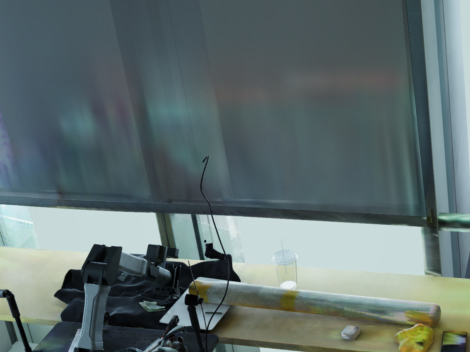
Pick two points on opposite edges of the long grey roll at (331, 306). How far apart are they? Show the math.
True span ≈ 7.5 cm
Opposite edges: (330, 315), (333, 293)
Span in pixels = √((333 - 330)² + (315 - 293)²) = 22 px
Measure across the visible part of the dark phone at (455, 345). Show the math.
True span ≈ 7.4 cm
Opposite edges: (441, 344), (465, 347)
Span in pixels = √((465 - 441)² + (347 - 344)²) = 24 px
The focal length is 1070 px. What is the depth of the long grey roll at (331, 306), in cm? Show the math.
Distance = focal length × true span / span in pixels = 1070 × 7.5 / 22 = 364.8 cm
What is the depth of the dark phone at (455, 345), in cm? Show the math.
Distance = focal length × true span / span in pixels = 1070 × 7.4 / 24 = 329.9 cm
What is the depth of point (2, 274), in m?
4.059
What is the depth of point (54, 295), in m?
3.770
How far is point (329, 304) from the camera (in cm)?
343.3
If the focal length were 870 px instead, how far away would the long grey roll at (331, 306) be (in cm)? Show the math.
Distance = focal length × true span / span in pixels = 870 × 7.5 / 22 = 296.6 cm
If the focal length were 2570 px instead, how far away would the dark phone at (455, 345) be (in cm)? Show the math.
Distance = focal length × true span / span in pixels = 2570 × 7.4 / 24 = 792.4 cm
